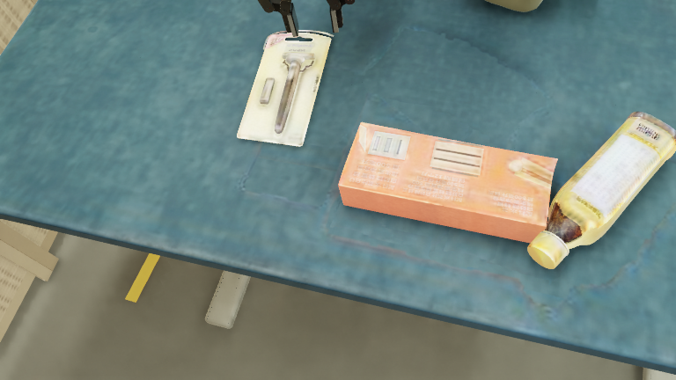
The range from the camera to the yellow bottle seen at (608, 181) is 60 centimetres.
The point at (11, 230) sits 141 centimetres from the camera.
The depth at the point at (425, 180) is 64 centimetres.
The straight-line distance between the razor seen at (294, 101) and the yellow bottle seen at (608, 181) is 40 centimetres.
Of the orange red box seen at (440, 182) and the razor seen at (294, 101), the one sitting further away is the razor.
Of the point at (216, 223) and the point at (660, 156), the shallower in depth is the point at (660, 156).
